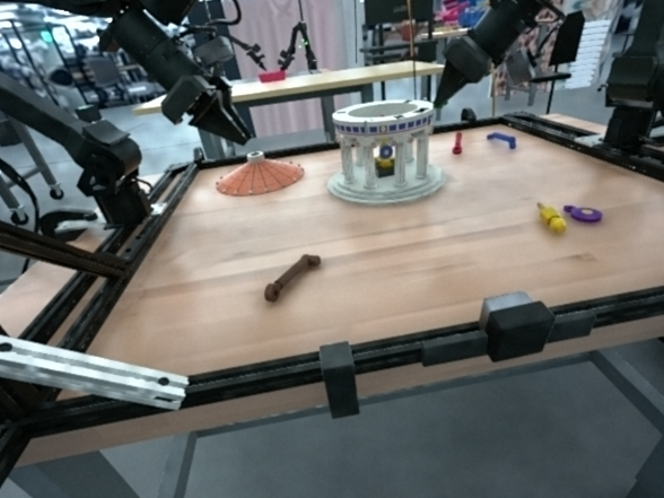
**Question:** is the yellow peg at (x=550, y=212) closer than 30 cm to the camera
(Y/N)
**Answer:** N

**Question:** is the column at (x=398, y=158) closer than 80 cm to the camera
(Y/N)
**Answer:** Y

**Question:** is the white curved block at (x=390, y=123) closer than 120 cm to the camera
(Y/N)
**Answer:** Y

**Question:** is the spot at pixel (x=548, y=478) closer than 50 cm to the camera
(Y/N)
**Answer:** N

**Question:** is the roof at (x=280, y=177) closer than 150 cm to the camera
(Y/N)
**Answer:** Y

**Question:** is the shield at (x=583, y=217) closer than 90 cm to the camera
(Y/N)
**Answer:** Y

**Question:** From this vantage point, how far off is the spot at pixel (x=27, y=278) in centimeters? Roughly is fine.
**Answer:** 54 cm

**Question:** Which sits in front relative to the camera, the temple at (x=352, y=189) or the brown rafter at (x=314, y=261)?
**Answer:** the brown rafter

